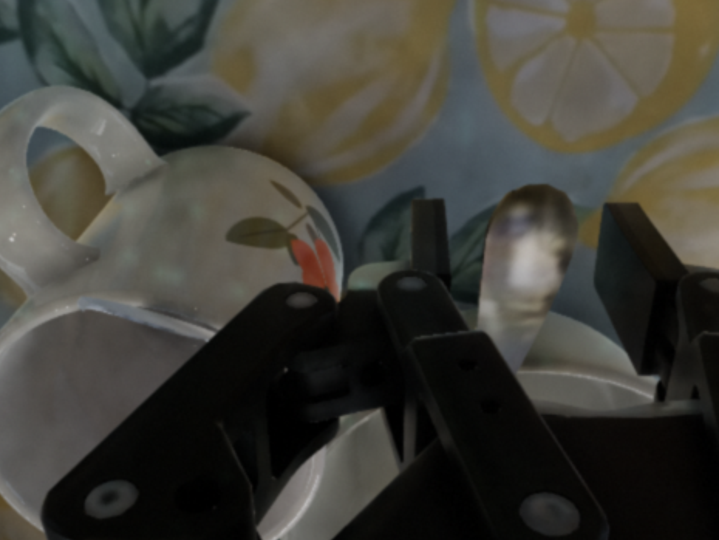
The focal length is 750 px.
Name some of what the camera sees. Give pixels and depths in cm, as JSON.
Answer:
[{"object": "silver utensil", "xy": [521, 274], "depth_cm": 16.2}]

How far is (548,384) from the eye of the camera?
27.5 centimetres

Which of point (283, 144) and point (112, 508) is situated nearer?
point (112, 508)

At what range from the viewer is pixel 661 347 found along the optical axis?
5.41 inches

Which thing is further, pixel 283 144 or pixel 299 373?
pixel 283 144

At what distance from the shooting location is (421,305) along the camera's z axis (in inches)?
4.75

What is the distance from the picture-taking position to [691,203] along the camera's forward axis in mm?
245

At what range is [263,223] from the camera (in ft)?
0.666

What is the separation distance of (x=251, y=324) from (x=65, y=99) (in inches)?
4.43

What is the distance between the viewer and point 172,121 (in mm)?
242

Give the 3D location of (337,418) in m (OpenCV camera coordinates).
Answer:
(-0.004, 0.026, 0.131)

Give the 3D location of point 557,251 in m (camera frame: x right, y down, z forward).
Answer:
(0.041, -0.004, 0.157)

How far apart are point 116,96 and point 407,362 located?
16.9 centimetres

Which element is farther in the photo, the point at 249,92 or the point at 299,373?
the point at 249,92

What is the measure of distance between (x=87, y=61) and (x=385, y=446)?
172mm

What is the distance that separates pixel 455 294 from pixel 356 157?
6.1 centimetres

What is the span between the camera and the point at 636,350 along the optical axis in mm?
144

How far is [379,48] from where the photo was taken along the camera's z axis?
0.740 feet
